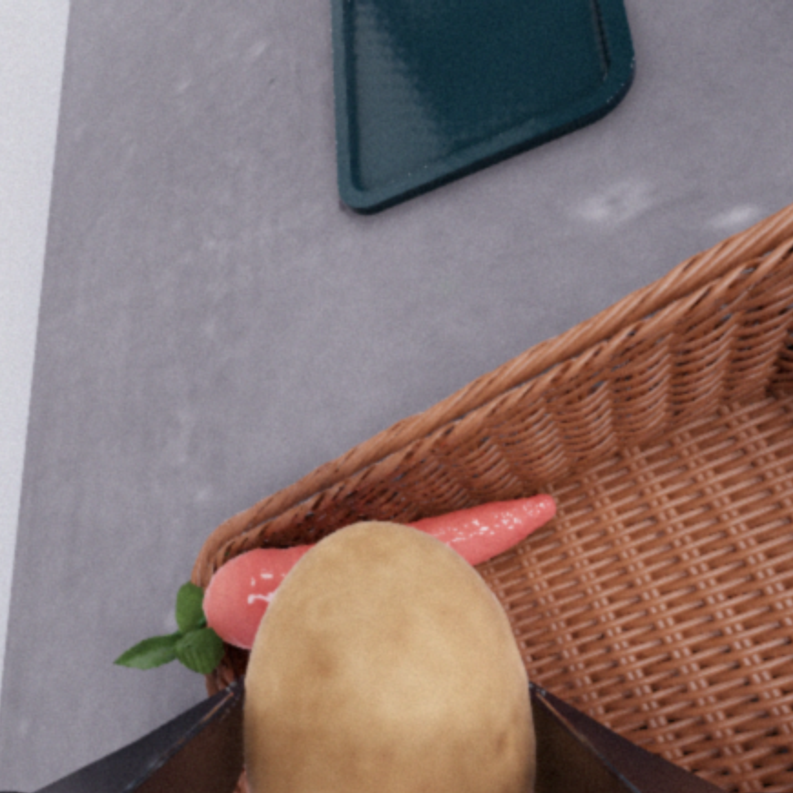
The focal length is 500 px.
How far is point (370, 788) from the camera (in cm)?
9.0
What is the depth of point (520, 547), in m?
0.208
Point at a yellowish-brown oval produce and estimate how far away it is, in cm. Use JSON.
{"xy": [427, 651], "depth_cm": 9.7}
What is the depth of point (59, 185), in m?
0.493
